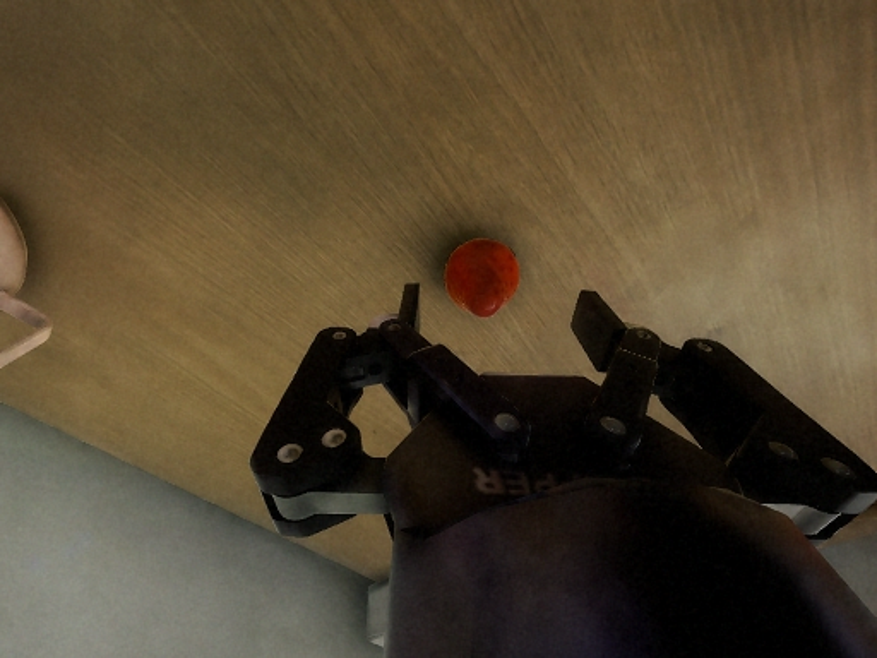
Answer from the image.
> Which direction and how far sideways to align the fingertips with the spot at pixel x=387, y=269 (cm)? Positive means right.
-6.2
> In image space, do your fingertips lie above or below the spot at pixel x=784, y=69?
below
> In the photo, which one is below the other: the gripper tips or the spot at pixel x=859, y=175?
the gripper tips
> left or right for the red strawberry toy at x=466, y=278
left
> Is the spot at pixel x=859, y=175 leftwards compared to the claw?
no
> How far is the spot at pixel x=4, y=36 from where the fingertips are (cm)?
25.5
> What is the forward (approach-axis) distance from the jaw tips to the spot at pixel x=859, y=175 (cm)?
4.7
